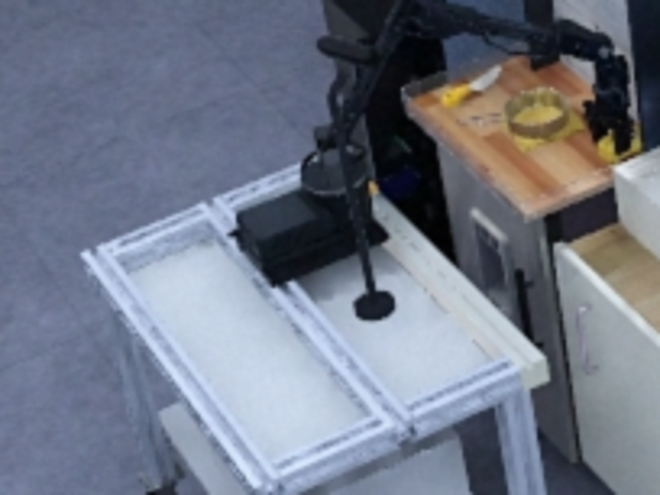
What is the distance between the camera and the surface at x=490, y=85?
3.53 m
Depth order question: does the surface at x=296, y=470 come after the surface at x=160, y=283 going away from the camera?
no
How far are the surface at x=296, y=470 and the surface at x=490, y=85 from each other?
0.92 m
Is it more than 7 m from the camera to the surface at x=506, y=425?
no
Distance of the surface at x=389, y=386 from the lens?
3.03 m
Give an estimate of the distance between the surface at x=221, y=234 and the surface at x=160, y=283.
0.12 m
